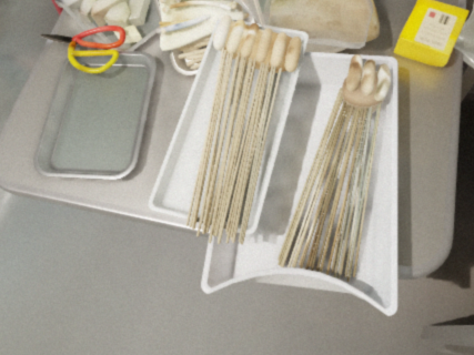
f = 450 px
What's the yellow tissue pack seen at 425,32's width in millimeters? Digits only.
91

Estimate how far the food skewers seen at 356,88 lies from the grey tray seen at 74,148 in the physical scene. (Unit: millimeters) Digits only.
492

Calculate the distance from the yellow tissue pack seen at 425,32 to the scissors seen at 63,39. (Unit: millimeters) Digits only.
665

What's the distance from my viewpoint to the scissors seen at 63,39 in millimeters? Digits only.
850

